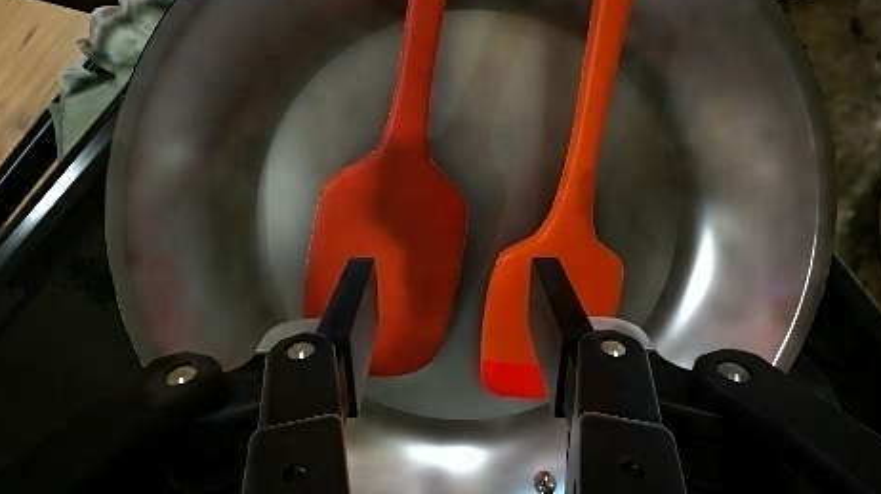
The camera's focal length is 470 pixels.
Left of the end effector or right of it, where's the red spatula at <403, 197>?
With respect to the fingers, the red spatula at <403, 197> is located on the left.

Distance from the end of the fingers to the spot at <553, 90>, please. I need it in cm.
The distance separating the spot at <553, 90> from the fingertips is 13.9 cm.

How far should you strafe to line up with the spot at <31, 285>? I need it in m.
Lining my fingers up with the spot at <31, 285> takes a sideways move of 0.237 m to the left.

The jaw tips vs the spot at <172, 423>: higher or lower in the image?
The jaw tips are higher in the image.

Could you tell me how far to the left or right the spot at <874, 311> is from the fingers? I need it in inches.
To line the gripper up with the spot at <874, 311>, it needs to move 9.5 in to the right.

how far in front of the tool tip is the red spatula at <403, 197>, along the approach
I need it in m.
The remaining forward travel before the fingers are even with the red spatula at <403, 197> is 0.087 m.

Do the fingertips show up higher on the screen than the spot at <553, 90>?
No.

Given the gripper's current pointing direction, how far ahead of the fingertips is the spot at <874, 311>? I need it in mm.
Projected onto the approach axis, the distance from the fingertips to the spot at <874, 311> comes to 113 mm.

